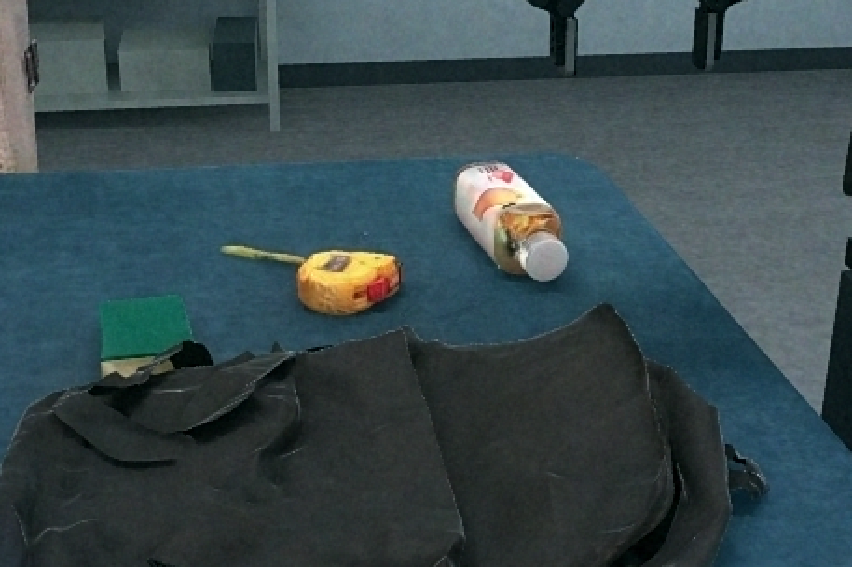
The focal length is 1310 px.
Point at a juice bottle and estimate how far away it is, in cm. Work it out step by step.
Pixel: (493, 222)
Opposite edges: (475, 239), (529, 185)
Size in the image = sqrt((529 - 475)^2 + (239 - 185)^2) = 76 px
True size ≈ 6.9 cm
Depth = focal length * true size / size in the image = 1310 * 6.9 / 76 = 118.9 cm
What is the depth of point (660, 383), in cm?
86.7
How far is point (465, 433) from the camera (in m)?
0.864
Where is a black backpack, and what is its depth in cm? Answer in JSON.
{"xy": [138, 534], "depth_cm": 75.6}
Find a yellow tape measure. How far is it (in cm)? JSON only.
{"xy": [351, 273], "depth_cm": 107.3}
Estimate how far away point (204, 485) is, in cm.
79.9
